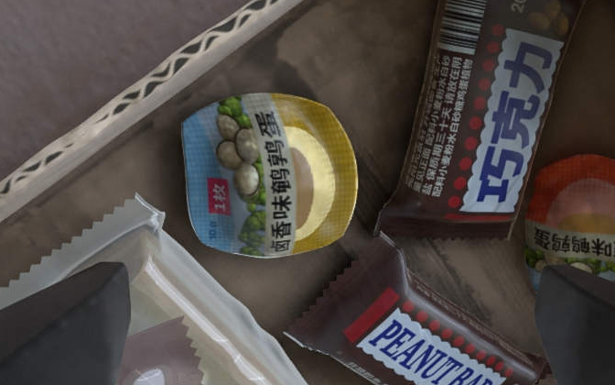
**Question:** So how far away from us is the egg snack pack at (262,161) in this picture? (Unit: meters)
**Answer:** 0.158 meters

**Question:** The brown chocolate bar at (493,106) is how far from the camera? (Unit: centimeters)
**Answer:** 16.4 centimeters

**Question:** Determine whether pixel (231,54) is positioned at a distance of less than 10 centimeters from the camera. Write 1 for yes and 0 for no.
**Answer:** 0

